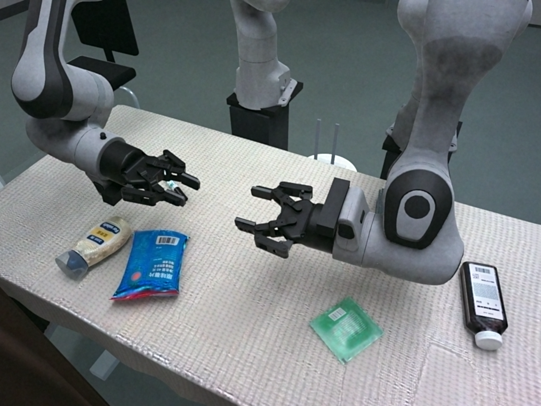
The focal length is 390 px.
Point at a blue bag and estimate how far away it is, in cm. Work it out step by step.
Location: (157, 276)
Endpoints: (127, 262), (180, 273)
Apparent span = √((180 − 127)² + (273 − 262)²) = 54 px
Actual span ≈ 10.6 cm
Distance from the camera = focal length × actual span ÷ apparent span = 390 × 10.6 ÷ 54 = 76.6 cm
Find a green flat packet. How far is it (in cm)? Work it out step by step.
Location: (353, 330)
Endpoints: (330, 308), (363, 349)
Apparent span = √((363 − 330)² + (349 − 308)²) = 53 px
Actual span ≈ 8.8 cm
Distance from the camera = focal length × actual span ÷ apparent span = 390 × 8.8 ÷ 53 = 64.8 cm
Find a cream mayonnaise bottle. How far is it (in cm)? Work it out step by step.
Location: (96, 248)
Endpoints: (81, 257), (126, 221)
Apparent span = √((126 − 81)² + (257 − 221)²) = 58 px
Actual span ≈ 11.1 cm
Distance from the camera = focal length × actual span ÷ apparent span = 390 × 11.1 ÷ 58 = 74.6 cm
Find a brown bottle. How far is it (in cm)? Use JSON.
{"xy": [486, 315], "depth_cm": 65.5}
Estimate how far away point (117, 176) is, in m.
0.69
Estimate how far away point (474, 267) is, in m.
0.72
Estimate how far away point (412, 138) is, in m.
0.62
